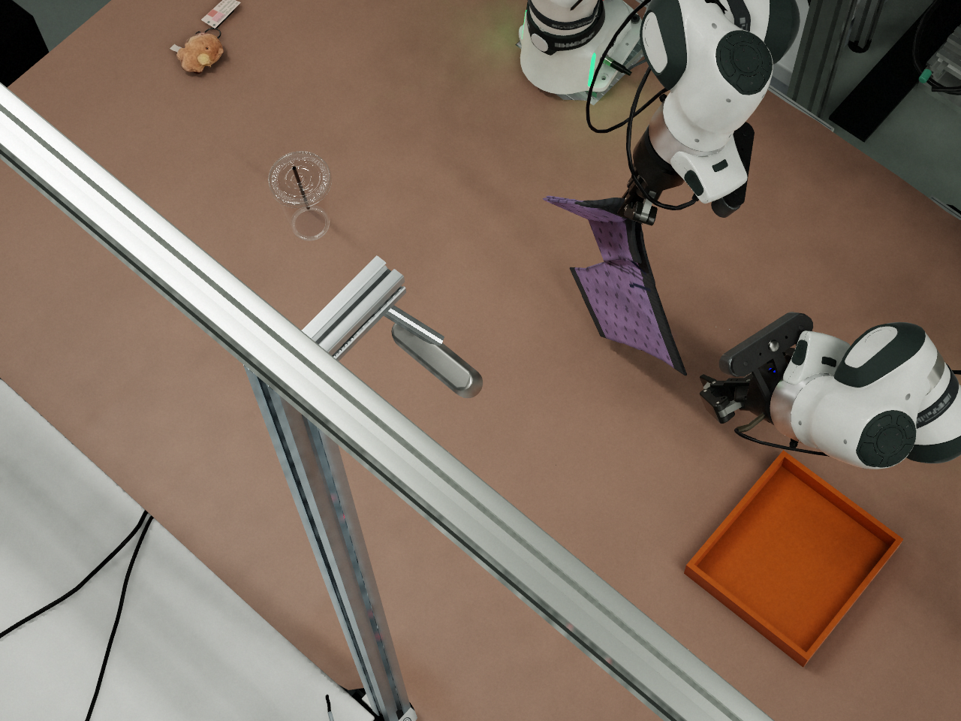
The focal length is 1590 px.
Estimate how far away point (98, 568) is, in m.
2.33
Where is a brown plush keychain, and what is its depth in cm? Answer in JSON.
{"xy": [207, 52], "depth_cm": 268.2}
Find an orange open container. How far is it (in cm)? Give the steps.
Location: (787, 552)
Edge pixels: (742, 619), (842, 493)
Apparent span = sqrt((842 - 742)**2 + (619 - 493)**2) = 161 px
Actual span ~ 24.0 cm
Distance from the camera = focal length * actual span / apparent span = 1590 * 24.0 / 161 = 237.0 cm
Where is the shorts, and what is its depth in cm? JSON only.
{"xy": [616, 295], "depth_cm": 227.1}
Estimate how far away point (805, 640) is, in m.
2.26
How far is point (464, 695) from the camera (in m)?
2.24
